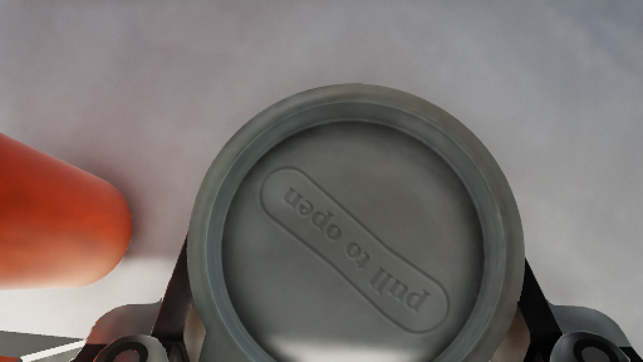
What distance separates the spot at pixel [39, 140] from the camera?
Answer: 16.1 cm
How far off is the spot at pixel [140, 71] from whoever took this picture?
Answer: 16.5 cm
Hey, which is nearer the camera, the spot at pixel [246, 14] or the spot at pixel [112, 249]?
Answer: the spot at pixel [112, 249]
Give the depth of the spot at pixel [289, 269] relative to the camera.
Answer: 10.9 cm
Based on this photo, what's the distance between the spot at pixel [39, 140] and the spot at pixel [99, 3]?
Answer: 5.0 cm
